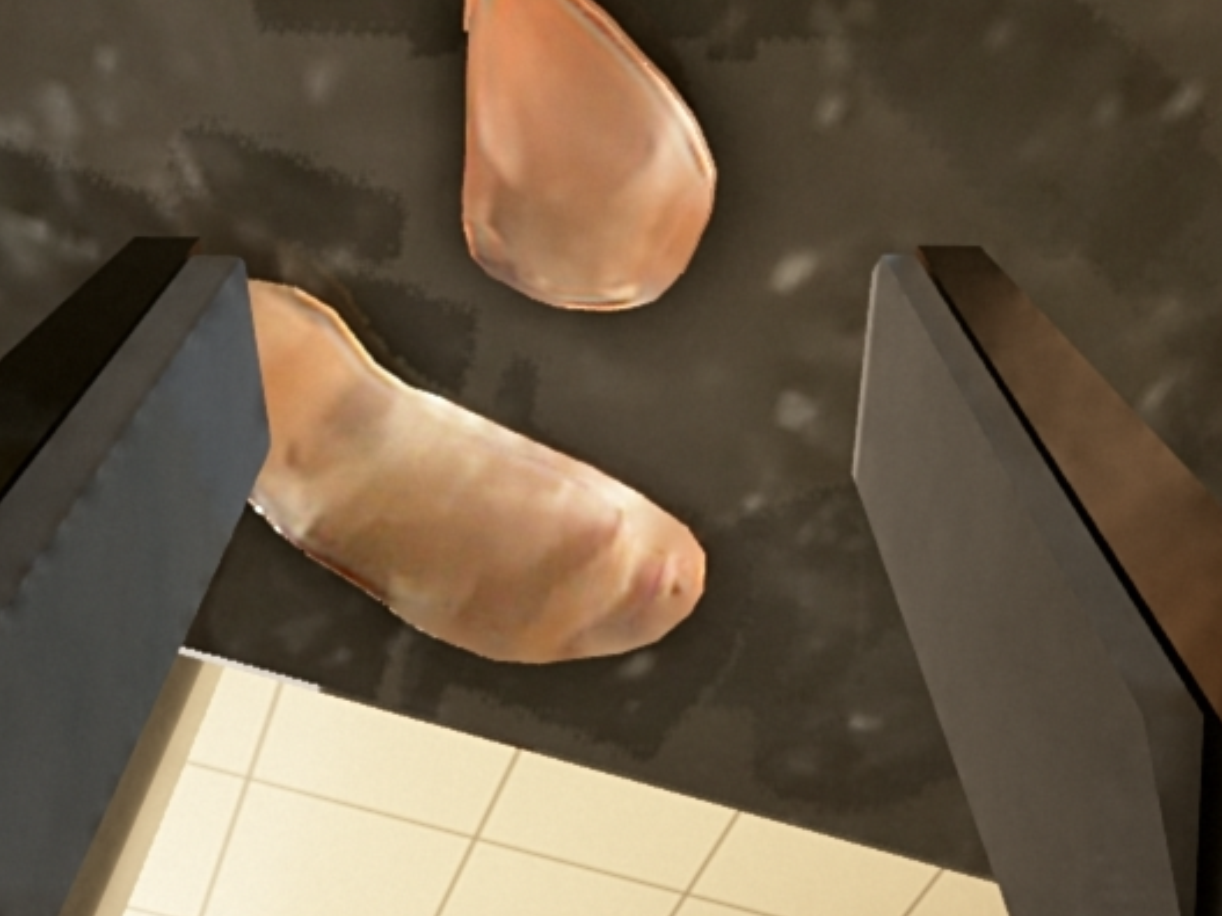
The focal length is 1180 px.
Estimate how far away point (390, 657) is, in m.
0.17
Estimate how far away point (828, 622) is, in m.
0.17
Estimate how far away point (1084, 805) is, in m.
0.04
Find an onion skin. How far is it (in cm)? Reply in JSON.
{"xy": [615, 214], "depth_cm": 12.2}
